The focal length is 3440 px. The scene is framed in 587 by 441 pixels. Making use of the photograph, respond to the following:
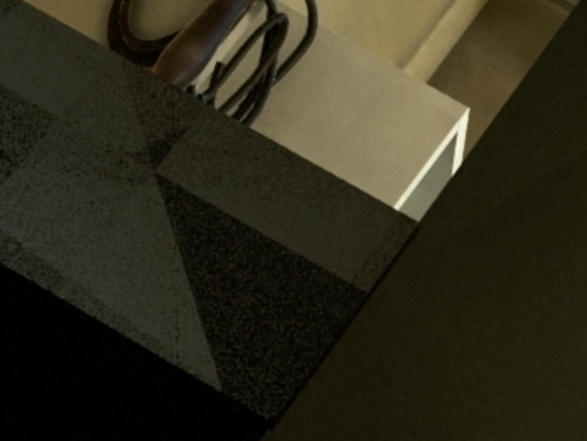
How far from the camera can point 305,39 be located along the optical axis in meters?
2.441

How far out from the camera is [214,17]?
236.3 centimetres

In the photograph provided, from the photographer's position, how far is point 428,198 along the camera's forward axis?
8.496 ft

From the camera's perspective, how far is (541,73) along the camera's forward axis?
1028mm

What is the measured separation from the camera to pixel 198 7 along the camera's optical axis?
2406mm

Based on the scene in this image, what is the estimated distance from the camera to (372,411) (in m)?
0.968

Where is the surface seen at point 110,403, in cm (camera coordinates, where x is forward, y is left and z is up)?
(101.3, 5.4, -5.4)

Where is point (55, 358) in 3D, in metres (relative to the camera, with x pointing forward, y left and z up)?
(1.013, 0.070, -0.041)

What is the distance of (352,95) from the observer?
2490 mm

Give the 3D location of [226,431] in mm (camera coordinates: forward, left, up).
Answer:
(982, 19, -60)

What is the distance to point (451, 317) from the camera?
0.985 metres

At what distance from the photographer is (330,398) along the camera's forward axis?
0.970 metres
